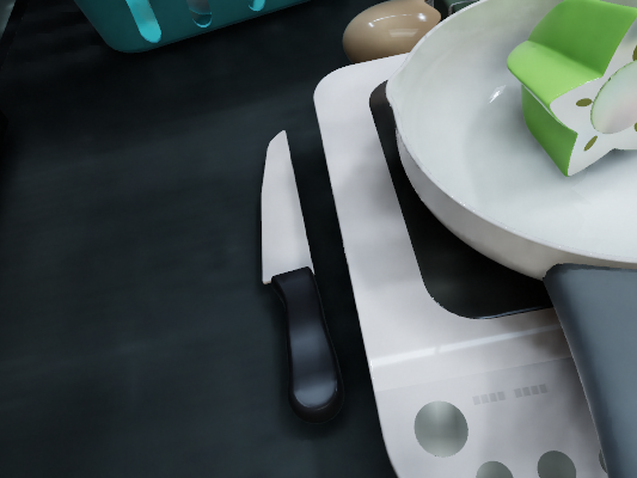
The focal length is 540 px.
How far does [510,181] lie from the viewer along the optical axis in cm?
17.3

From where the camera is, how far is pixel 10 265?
23.1cm

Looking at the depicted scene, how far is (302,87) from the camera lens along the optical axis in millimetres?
278

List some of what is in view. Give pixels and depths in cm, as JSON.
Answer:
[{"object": "green food", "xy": [617, 81], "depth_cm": 15.0}, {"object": "toy paring knife", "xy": [281, 259], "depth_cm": 20.5}]

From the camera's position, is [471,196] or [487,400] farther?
[471,196]

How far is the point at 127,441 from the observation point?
0.580 feet

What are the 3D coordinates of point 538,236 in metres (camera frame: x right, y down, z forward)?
(0.064, -0.001, 0.159)

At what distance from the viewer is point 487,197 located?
170 mm

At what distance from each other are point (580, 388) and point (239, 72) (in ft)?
0.758

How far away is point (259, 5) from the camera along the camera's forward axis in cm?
33.0

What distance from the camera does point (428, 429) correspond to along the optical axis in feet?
0.445

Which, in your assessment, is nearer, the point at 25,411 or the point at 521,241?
the point at 521,241

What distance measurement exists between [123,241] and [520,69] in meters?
0.167

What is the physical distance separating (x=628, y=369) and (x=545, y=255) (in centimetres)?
3.2

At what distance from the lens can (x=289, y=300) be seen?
0.618ft

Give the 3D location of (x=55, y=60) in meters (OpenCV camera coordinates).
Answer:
(-0.162, -0.110, 0.330)

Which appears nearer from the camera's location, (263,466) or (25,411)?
(263,466)

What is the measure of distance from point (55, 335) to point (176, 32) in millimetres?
188
